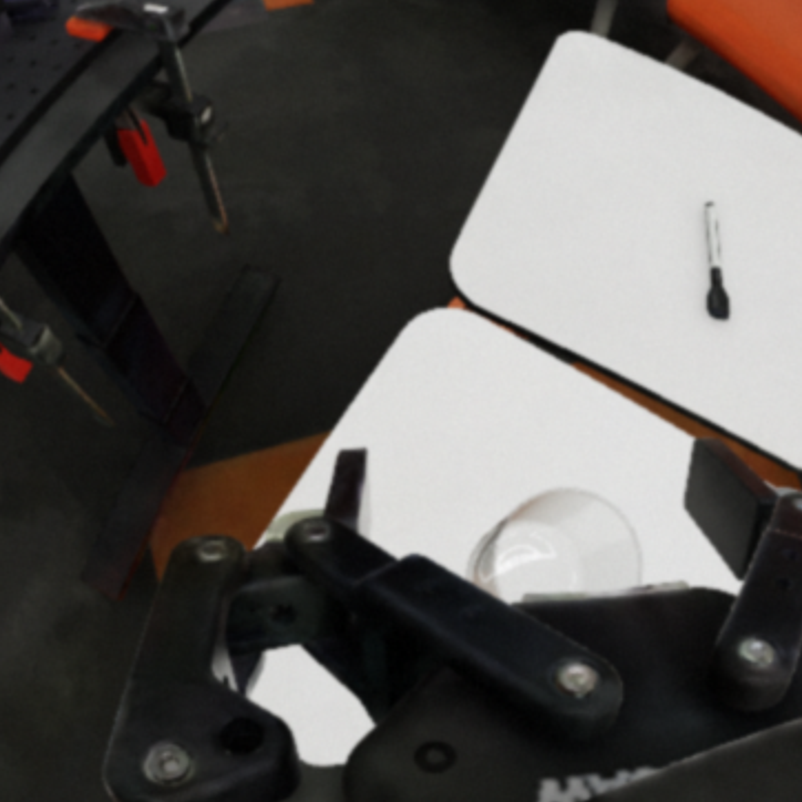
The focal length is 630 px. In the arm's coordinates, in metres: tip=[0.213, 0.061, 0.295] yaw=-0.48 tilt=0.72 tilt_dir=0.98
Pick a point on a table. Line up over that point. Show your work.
Table: at (625, 200)
Spot straight below the gripper: (427, 555)
Gap right in the image ≈ 0.185 m
Gap up in the image ≈ 0.292 m
Image right, in the arm's axes = (cos(yaw), sin(yaw)) = (cos(-0.48), sin(-0.48)) = (0.887, -0.462)
Image up, in the arm's axes = (-sin(yaw), cos(yaw)) = (0.462, 0.887)
Move = gap right × image right + gap up × image up = 0.185 × (0.887, -0.462) + 0.292 × (0.462, 0.887) = (0.299, 0.174) m
New position = tip + move = (0.213, 0.061) + (0.299, 0.174) = (0.512, 0.235) m
Distance to move = √(0.299² + 0.174²) = 0.346 m
Lined up before moving (within 0.02 m)? 0.346 ≥ 0.02, so no
